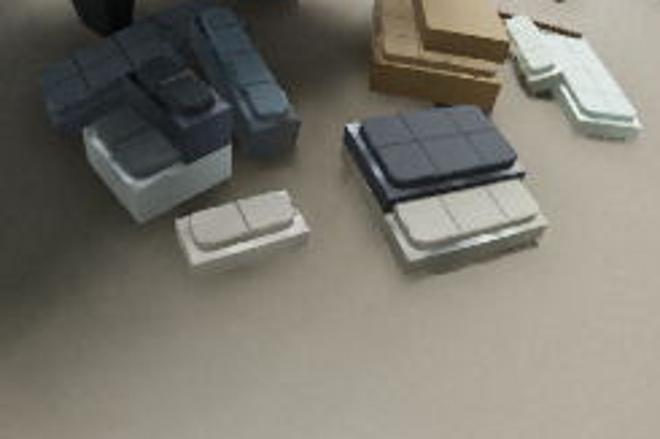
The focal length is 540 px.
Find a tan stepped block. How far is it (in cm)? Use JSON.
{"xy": [440, 6], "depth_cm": 9.9}
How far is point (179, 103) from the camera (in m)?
0.07
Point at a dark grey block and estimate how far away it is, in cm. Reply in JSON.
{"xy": [462, 133], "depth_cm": 7.7}
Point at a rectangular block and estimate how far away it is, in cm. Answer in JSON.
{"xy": [141, 179], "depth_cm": 6.9}
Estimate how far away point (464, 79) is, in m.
0.09
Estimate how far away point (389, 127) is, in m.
0.08
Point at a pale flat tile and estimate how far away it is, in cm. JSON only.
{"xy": [580, 95], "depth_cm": 9.3}
